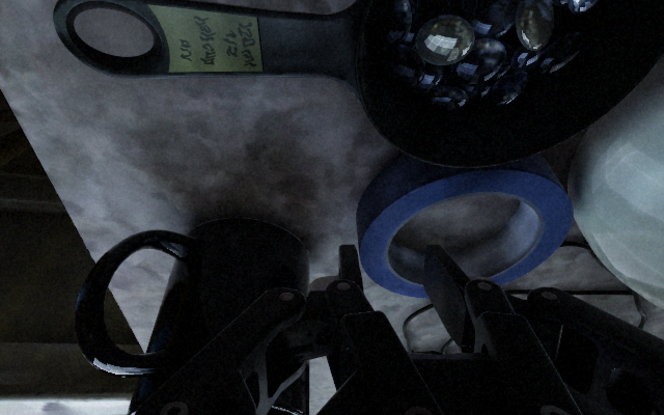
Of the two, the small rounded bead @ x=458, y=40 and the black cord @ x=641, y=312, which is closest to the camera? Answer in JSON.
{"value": "small rounded bead"}
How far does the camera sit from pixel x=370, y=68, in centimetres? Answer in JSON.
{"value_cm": 13.0}
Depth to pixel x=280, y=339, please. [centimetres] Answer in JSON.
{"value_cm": 11.3}
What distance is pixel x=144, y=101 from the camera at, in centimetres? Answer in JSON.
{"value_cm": 15.2}
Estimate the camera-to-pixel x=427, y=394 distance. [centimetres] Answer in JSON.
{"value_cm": 7.3}
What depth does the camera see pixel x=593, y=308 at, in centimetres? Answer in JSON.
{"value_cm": 11.0}
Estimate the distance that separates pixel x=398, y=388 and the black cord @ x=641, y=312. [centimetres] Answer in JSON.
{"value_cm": 33.1}
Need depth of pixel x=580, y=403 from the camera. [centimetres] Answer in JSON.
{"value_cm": 7.9}
